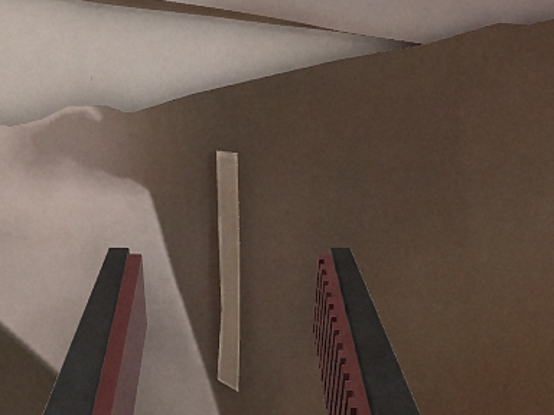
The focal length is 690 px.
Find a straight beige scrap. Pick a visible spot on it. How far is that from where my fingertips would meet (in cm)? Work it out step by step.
Where the fingertips would meet: at (229, 292), depth ≈ 16.1 cm
Straight beige scrap: at (232, 368), depth ≈ 21.2 cm
Ahead = object depth - fingertip depth = 21.2 - 16.1 = 5.1 cm
Right of the fingertips ≈ 0.1 cm
Down from the fingertips ≈ 2.8 cm
Distance = √(ahead² + right² + down²) = √(5.1² + 0.1² + 2.8²) = 5.8 cm
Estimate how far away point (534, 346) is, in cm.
21.4
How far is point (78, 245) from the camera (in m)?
0.204
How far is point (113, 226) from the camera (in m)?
0.202
